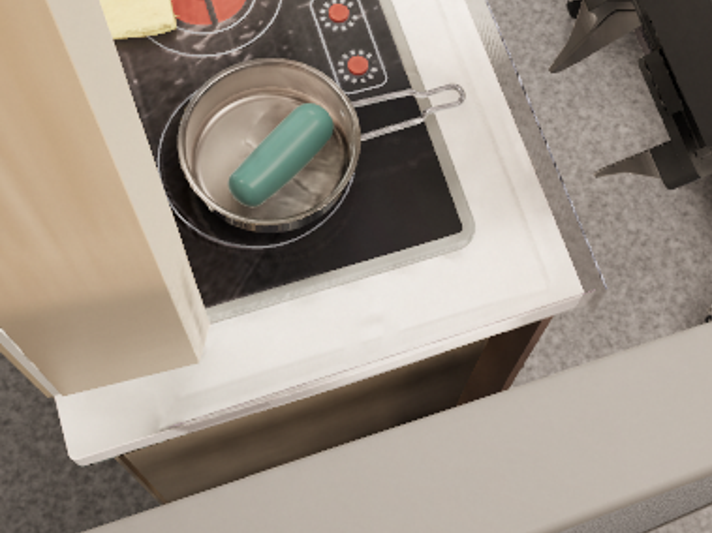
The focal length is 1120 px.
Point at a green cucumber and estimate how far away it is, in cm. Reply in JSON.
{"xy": [250, 182], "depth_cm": 58.8}
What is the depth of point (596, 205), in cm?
135.2
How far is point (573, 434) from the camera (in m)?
0.333
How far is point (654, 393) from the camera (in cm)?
34.1
